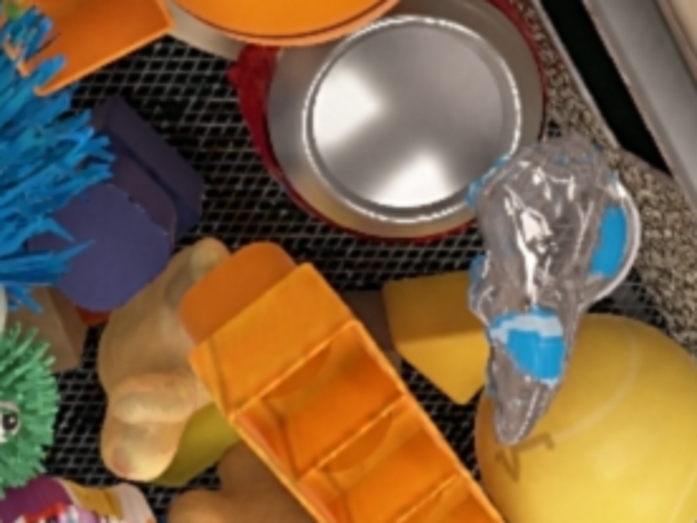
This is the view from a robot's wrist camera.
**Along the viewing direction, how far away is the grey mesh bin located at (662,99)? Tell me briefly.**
Somewhere near 10.0 in.

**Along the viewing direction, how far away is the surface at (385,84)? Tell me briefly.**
Somewhere near 11.2 in.

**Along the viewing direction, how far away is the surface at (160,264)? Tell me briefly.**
Somewhere near 11.9 in.

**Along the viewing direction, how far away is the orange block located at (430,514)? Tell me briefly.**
Somewhere near 13.4 in.

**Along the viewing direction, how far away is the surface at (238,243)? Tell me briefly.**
Somewhere near 13.7 in.

